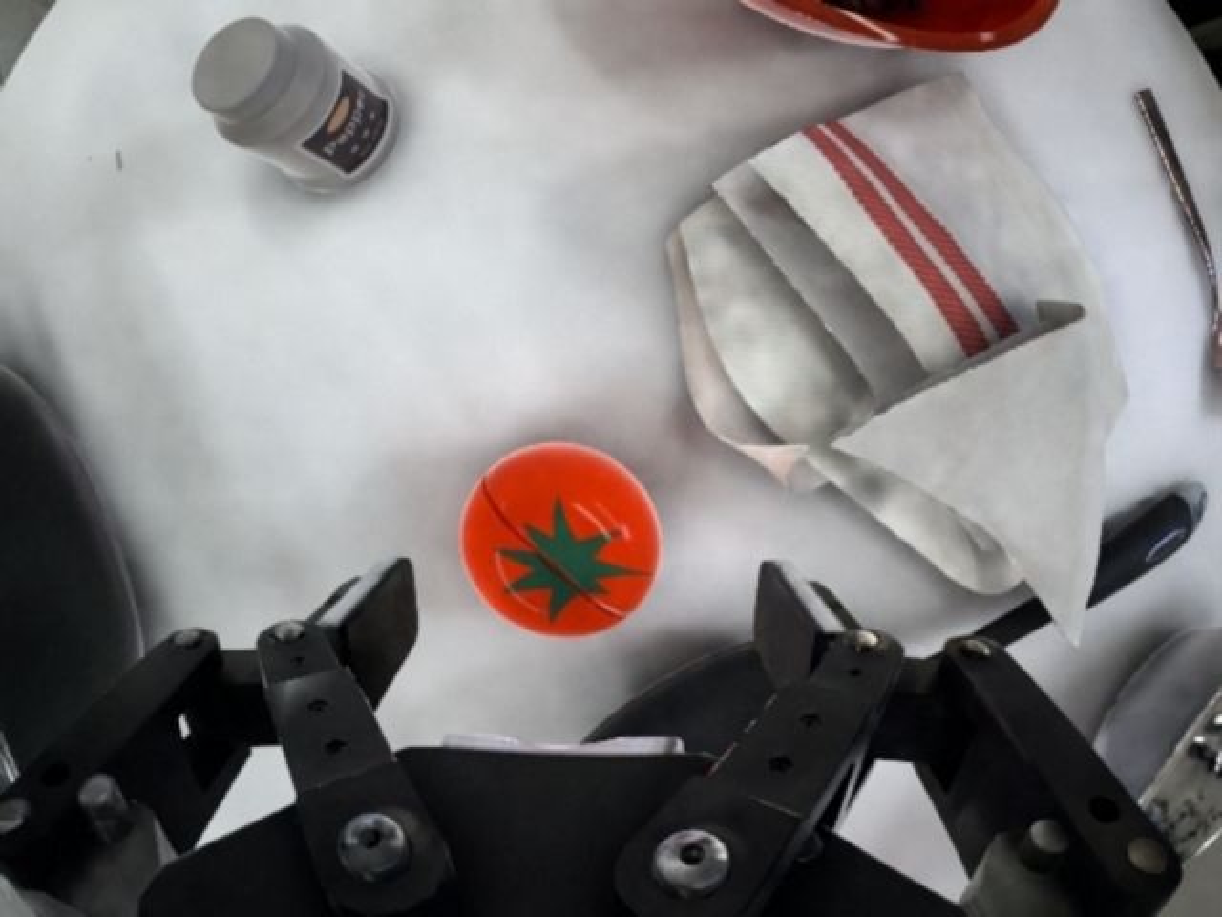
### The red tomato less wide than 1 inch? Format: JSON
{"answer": false}

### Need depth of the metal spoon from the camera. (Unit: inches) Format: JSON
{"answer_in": 6.2}

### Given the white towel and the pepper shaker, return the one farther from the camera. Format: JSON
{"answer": "white towel"}

